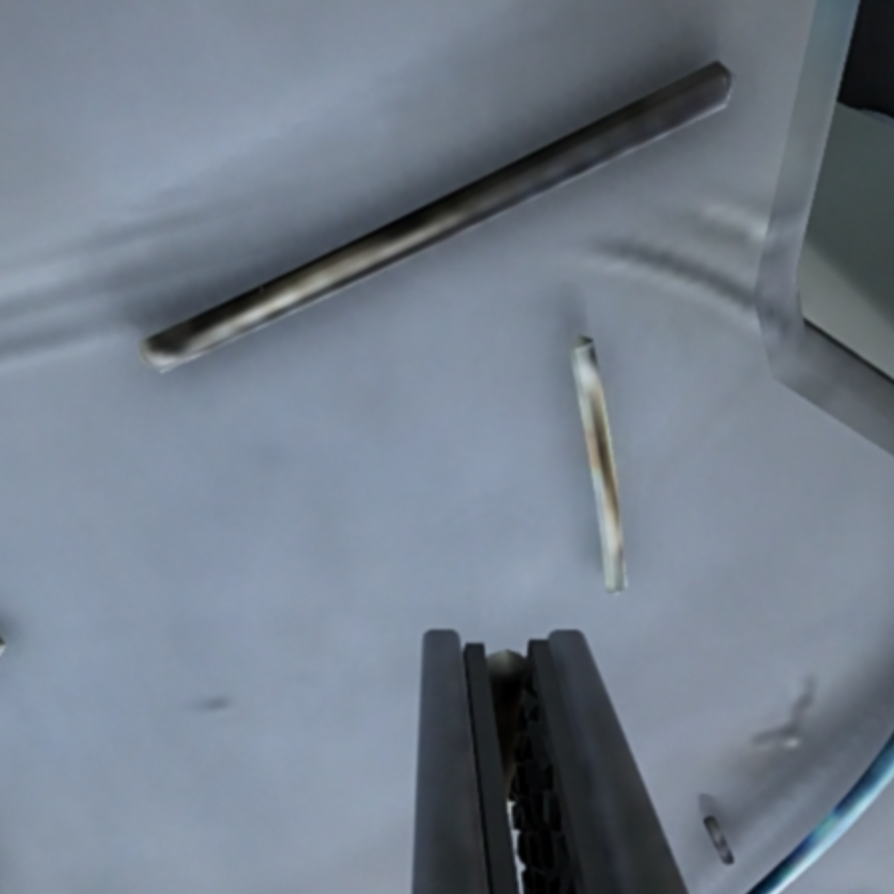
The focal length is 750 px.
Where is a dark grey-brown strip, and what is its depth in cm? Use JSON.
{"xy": [548, 165], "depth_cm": 8.2}
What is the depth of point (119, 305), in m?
0.095
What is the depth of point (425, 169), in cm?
8.6
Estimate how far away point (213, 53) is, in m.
0.081
